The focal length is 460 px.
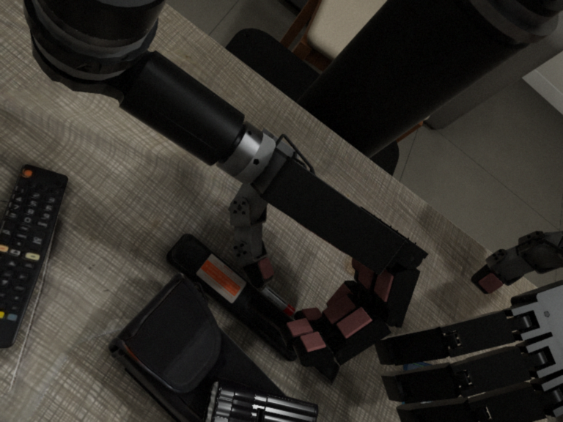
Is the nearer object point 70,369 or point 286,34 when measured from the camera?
point 70,369

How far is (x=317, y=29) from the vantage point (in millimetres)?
1164

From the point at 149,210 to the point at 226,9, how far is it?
1397 millimetres

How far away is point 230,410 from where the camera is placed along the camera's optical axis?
1.266 feet

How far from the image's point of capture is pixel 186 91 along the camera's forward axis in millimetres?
336

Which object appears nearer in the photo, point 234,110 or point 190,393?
point 234,110

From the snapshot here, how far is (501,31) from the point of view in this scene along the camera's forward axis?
514mm

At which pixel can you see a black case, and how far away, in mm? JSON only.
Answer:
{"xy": [174, 330], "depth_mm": 404}

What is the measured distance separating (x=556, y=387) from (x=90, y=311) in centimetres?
43.7

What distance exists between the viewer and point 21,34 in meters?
0.52

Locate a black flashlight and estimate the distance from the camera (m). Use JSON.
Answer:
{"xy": [221, 407], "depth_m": 0.383}

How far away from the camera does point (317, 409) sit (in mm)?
429

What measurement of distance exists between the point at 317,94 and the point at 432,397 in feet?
1.61

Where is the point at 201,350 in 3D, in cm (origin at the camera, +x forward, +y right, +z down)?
(40.9, -7.2, 12.4)

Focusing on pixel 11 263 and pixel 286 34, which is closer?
pixel 11 263

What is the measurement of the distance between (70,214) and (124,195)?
59 mm

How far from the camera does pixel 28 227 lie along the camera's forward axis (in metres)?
0.43

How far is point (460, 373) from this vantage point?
1.389 feet

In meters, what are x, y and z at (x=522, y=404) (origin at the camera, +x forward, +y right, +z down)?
(0.405, 0.213, 0.171)
